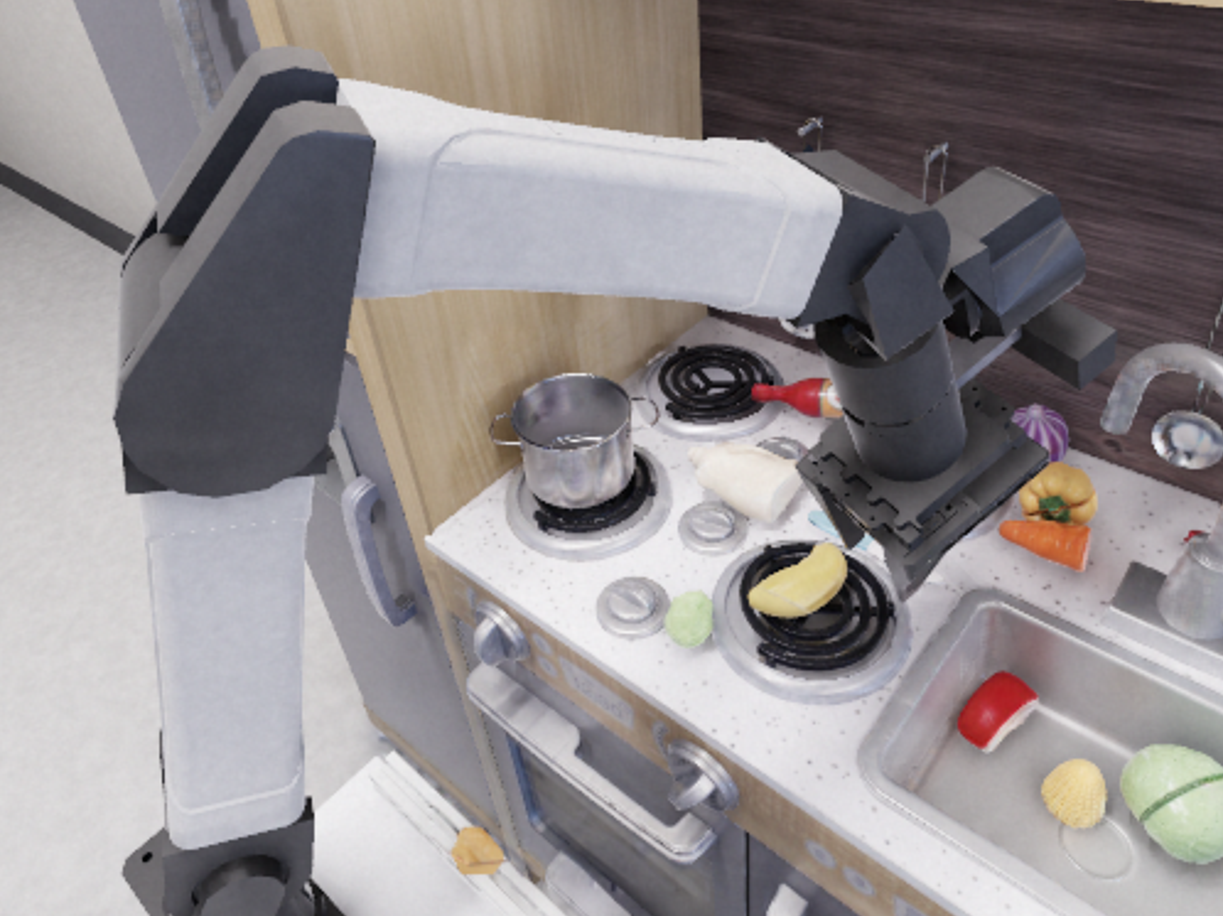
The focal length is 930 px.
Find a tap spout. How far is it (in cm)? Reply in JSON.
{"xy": [1197, 357], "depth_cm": 52.9}
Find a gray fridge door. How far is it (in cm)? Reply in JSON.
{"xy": [364, 553], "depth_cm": 77.9}
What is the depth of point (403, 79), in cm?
58.0
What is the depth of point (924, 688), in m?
0.586
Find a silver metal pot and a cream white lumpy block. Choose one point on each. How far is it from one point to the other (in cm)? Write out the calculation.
Silver metal pot: pixel (553, 416), depth ≈ 76.9 cm
Cream white lumpy block: pixel (733, 477), depth ≈ 70.9 cm
Offset across the image ≈ 14.6 cm
Depth offset = 76.9 − 70.9 = 6.0 cm
Distance = √(offset across the image² + depth offset²) = √(14.6² + 6.0²) = 15.8 cm
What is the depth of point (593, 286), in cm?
33.2
